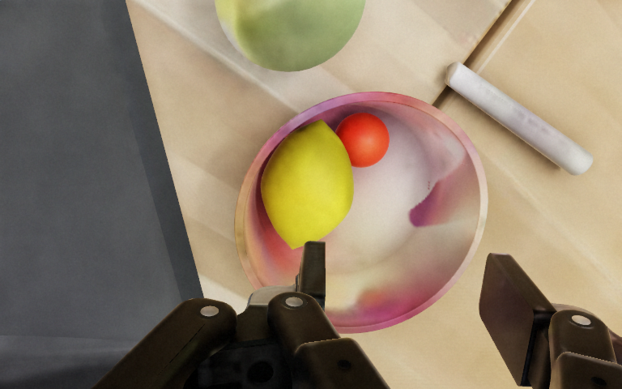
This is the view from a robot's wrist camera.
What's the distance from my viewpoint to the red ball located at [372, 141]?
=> 0.26 m
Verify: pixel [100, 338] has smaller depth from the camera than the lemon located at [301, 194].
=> no
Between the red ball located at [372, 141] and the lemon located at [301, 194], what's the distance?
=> 0.04 m
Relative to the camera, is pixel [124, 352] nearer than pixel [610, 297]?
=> yes
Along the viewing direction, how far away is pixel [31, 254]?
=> 0.28 m
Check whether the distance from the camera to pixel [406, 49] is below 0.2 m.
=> no
